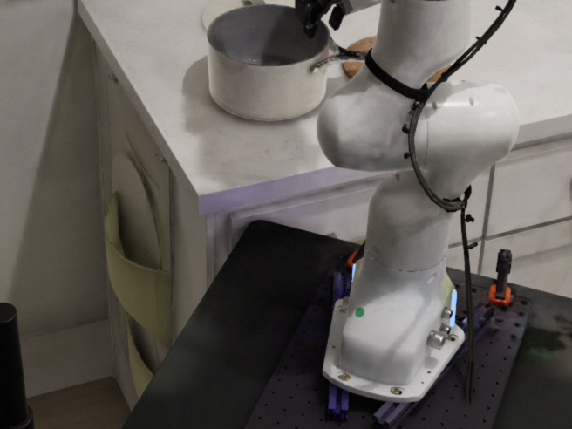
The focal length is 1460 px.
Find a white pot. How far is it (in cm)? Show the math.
Position in the image: (240, 43)
Endpoints: (208, 62), (342, 62)
Apparent size = 342 - 208 = 134 px
Actual size ~ 21.4 cm
Depth = focal length * actual size / apparent size = 1460 * 21.4 / 134 = 233.2 cm
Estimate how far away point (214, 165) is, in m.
2.236
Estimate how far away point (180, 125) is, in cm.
232.0
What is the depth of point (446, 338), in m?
1.998
